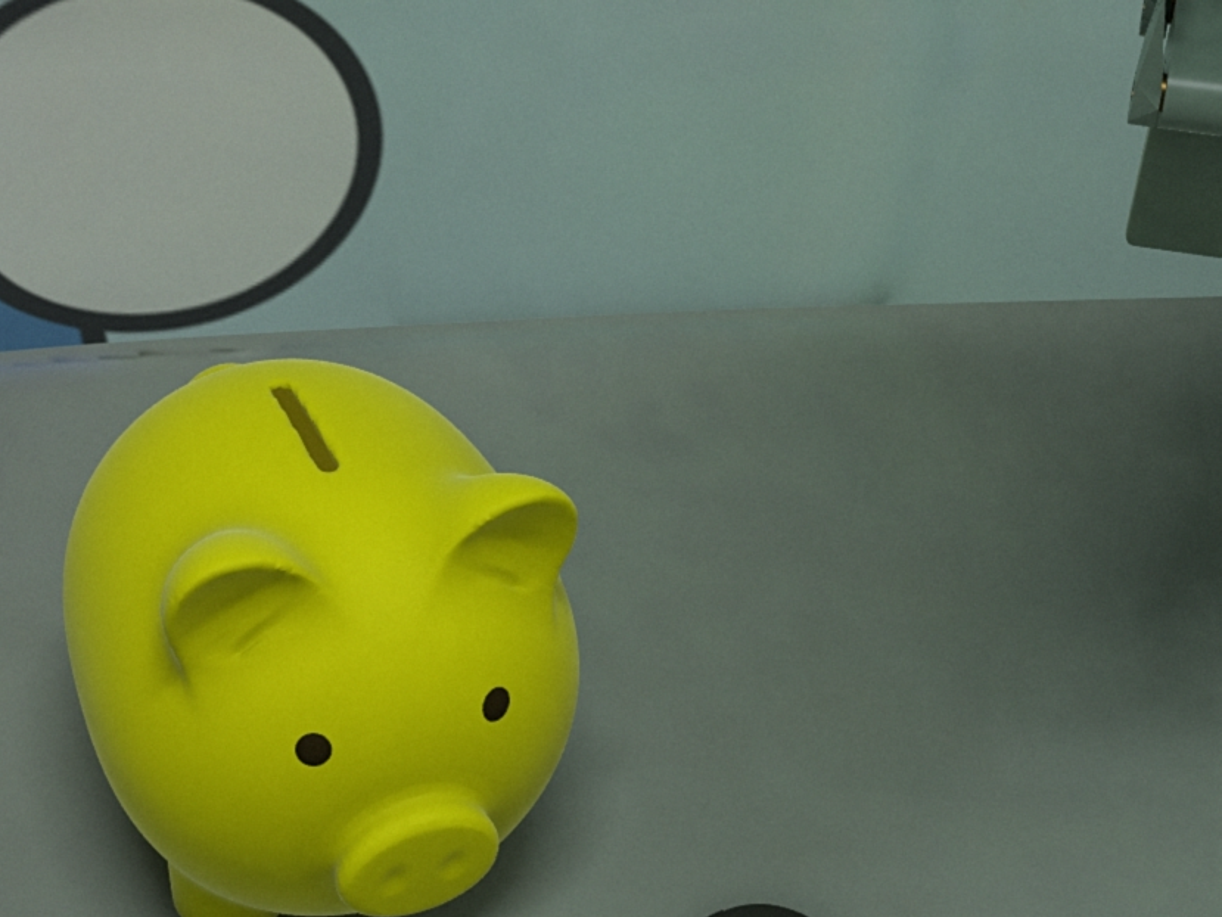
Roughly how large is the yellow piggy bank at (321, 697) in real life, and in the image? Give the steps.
Real size ≈ 10.1 cm
Edges: (318, 361), (324, 915)
Size in the image = sqrt((324 - 318)^2 + (915 - 361)^2) = 554 px
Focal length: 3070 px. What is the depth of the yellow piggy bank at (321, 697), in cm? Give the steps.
Distance = focal length * real size / size in the image = 3070 * 10.1 / 554 = 56.0 cm
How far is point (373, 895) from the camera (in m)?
0.540
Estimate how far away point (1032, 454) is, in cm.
69.5
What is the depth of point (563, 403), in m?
0.694
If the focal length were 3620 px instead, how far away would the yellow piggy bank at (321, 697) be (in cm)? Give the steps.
Distance = focal length * real size / size in the image = 3620 * 10.1 / 554 = 66.0 cm
